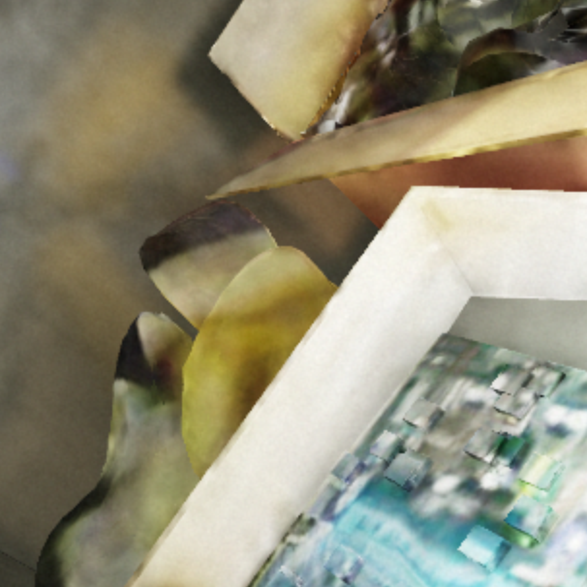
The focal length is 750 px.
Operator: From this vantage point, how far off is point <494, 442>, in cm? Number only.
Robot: 24.8
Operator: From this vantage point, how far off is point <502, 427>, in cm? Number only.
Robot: 25.7
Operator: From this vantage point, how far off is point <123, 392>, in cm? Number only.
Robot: 39.9
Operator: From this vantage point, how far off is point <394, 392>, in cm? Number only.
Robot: 29.9
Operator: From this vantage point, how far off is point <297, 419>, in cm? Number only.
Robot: 29.6
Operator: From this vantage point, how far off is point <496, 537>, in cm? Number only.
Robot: 22.8
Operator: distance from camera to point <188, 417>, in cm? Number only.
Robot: 35.2
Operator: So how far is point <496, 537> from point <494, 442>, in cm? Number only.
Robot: 3.2
